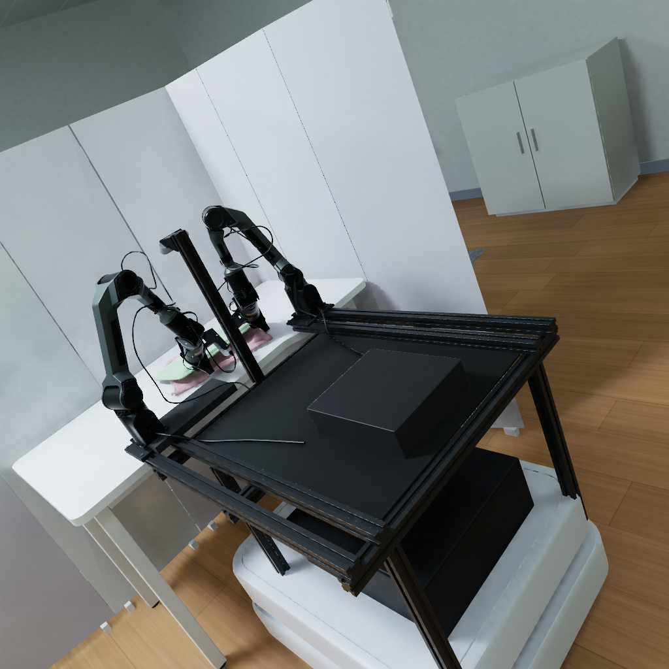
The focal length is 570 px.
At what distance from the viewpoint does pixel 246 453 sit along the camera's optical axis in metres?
1.29

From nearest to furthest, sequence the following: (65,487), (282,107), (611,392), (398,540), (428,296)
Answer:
1. (398,540)
2. (65,487)
3. (282,107)
4. (428,296)
5. (611,392)

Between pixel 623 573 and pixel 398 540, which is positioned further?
pixel 623 573

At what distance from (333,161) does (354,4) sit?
0.45 m

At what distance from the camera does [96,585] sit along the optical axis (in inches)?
81.31

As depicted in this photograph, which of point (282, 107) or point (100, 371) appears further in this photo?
point (100, 371)

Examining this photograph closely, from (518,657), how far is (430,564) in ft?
1.10

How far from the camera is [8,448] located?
1849 mm

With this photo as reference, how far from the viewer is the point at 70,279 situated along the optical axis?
1943 millimetres

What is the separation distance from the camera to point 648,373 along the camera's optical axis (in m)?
2.14

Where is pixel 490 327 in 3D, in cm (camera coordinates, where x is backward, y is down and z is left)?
(-133.5, -1.6, -36.9)

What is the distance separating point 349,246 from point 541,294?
140.3cm

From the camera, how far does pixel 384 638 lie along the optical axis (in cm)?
123.9

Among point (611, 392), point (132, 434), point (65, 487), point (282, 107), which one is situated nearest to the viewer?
point (132, 434)

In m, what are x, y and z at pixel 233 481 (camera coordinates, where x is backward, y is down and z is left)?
(-1.391, 0.362, 0.248)

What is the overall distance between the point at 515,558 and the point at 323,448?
1.691ft

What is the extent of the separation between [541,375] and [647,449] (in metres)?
0.89

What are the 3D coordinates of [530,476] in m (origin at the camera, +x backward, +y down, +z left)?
(-1.468, 0.368, -0.507)

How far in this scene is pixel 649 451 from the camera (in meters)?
1.83

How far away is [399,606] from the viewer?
124.0 cm

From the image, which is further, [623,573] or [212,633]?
[212,633]

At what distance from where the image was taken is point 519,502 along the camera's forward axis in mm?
1333

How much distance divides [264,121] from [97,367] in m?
1.04
